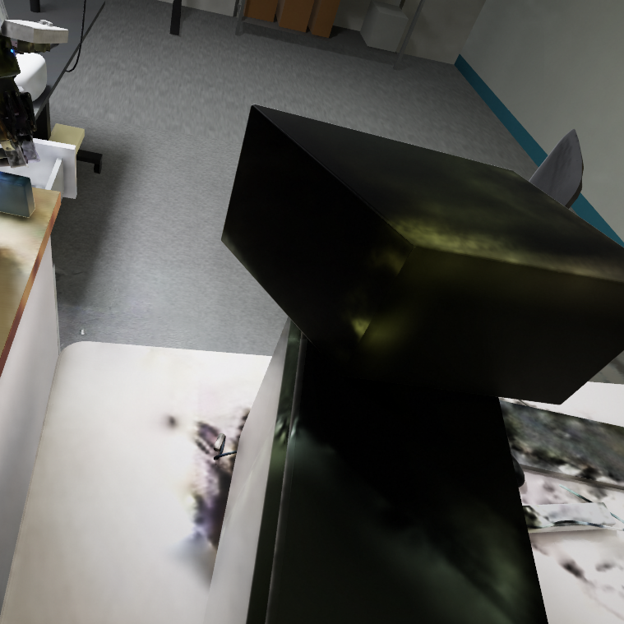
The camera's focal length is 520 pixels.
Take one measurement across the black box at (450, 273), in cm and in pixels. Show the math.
Actual span ≈ 22.9 cm
Edges: (421, 386), (479, 161)
Span in the image = √((479 - 421)² + (386 - 161)²) = 232 px
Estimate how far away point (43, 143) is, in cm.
109.7
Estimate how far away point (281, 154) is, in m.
0.489
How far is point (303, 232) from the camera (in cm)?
49.7
